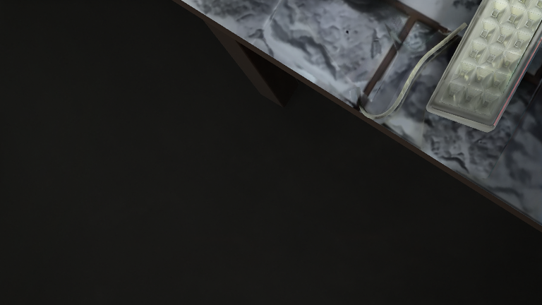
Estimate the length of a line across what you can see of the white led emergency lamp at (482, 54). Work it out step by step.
Physical span ≈ 4.8 cm
Edges: (459, 42), (523, 76)
Apparent span = sqrt((523 - 459)^2 + (76 - 42)^2) = 72 px
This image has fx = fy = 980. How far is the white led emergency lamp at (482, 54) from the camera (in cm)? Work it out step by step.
Depth = focal length * physical span / apparent span = 980 * 4.8 / 72 = 65.3 cm
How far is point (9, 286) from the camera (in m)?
1.489
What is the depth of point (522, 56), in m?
0.678
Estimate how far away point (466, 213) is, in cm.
140.6
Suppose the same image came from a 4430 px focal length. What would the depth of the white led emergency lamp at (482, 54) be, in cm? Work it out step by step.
Depth = focal length * physical span / apparent span = 4430 * 4.8 / 72 = 295.3 cm
